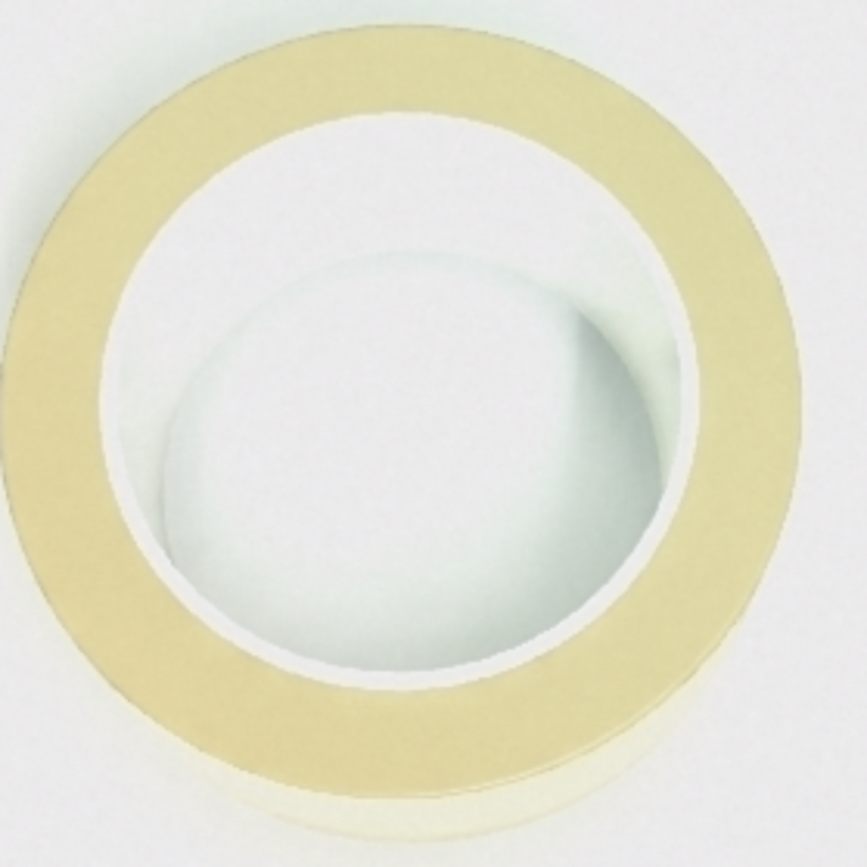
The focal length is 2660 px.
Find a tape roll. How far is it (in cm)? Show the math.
Location: (191, 175)
Opposite edges: (119, 136), (691, 708)
Span in the image = sqrt((691 - 119)**2 + (708 - 136)**2) = 809 px
Real span ~ 10.6 cm
Distance = focal length * real span / span in the image = 2660 * 10.6 / 809 = 34.9 cm
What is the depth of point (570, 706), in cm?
33.2
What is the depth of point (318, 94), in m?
0.355
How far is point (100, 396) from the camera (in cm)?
34.3
